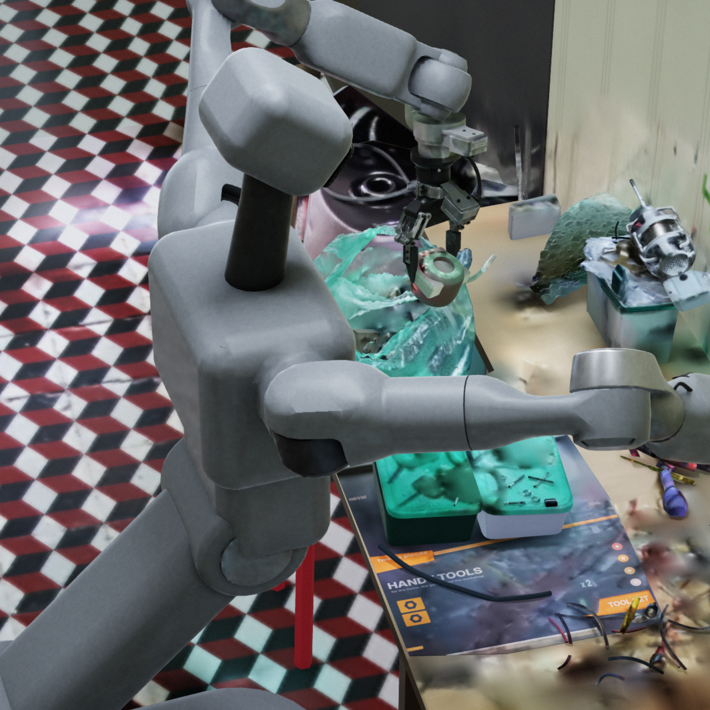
Query: How far is the grey rectangular block near (538, 216) from me, looking through this camera? I need it in centimeters.
Result: 399 cm
Query: How far is the spot at (608, 314) from me, looking through this camera? I need it in centimeters.
Result: 372 cm
Query: How far is the spot at (337, 166) from me, looking through this camera? I need it in centimeters.
Result: 275 cm
Query: How far is the spot at (214, 84) from me, looking through this camera? I need it in centimeters.
Result: 274 cm
Query: How far is the spot at (255, 500) from me, looking through this camera? I need it in centimeters.
Result: 295 cm
